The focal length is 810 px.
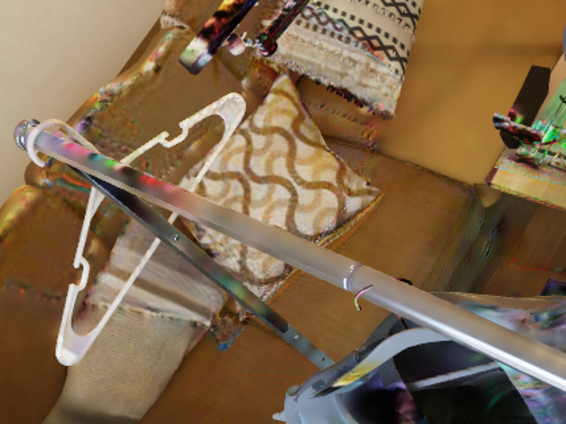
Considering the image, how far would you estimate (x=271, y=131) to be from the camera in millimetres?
2023

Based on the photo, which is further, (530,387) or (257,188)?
(257,188)

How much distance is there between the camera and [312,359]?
1.328m

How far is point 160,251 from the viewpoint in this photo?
2006 mm

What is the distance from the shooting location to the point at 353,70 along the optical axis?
6.845 feet

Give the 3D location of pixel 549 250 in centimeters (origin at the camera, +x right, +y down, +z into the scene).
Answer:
(75.5, 10.9, 228.9)

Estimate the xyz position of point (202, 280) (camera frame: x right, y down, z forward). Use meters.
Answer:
(-0.204, 0.175, 2.048)

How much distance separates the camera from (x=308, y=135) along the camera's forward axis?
2031 millimetres

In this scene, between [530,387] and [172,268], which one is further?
[172,268]

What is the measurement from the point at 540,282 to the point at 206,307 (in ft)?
3.077

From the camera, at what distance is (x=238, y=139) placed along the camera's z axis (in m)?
2.020

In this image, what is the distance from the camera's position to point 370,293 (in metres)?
0.565

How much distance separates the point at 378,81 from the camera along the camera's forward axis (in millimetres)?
2086

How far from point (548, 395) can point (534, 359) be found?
0.222 meters

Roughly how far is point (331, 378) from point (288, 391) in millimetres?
44

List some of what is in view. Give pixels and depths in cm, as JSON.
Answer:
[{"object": "white clothes hanger", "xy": [74, 345], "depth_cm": 95.4}]

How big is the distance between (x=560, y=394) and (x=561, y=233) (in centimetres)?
170.0
